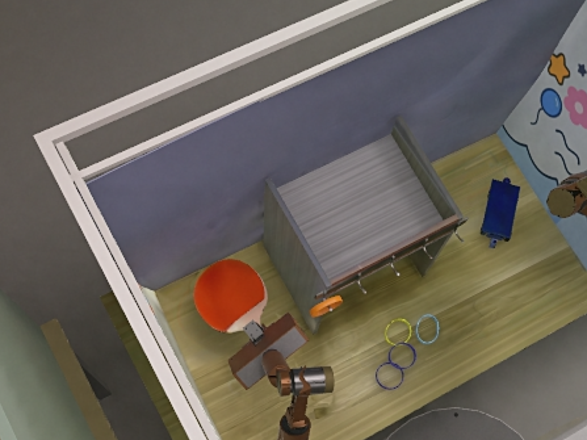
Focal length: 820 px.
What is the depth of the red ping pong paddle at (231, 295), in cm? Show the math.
Real size ≈ 16.3 cm
Edge pixels: (194, 297), (267, 294)
Size in pixels = sqrt((267 - 194)^2 + (297 - 294)^2) = 73 px
Depth = focal length * real size / size in pixels = 820 * 16.3 / 73 = 183.1 cm
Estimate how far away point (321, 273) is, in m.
1.614
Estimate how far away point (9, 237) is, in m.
2.734
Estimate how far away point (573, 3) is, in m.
1.645
